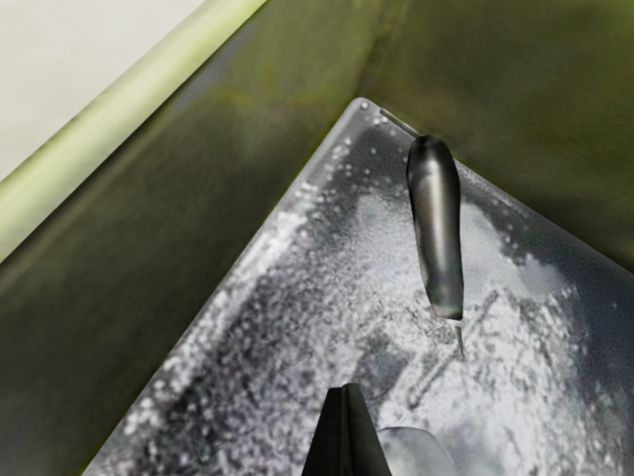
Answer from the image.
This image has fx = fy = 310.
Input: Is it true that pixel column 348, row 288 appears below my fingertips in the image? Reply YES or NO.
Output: NO
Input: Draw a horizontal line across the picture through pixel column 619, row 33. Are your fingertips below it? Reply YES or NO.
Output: YES
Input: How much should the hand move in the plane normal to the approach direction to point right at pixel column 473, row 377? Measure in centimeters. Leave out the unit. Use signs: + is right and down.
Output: 8.9, 9.3
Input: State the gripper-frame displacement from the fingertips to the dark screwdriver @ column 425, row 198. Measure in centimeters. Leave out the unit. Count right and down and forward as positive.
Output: 6.3, -1.4, 14.1
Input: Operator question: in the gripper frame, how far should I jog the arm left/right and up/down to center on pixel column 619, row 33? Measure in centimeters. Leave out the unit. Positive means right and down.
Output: 12.4, -10.8
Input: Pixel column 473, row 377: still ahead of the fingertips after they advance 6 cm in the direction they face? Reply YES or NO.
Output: YES
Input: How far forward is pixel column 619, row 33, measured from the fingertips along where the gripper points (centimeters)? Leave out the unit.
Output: 8.8
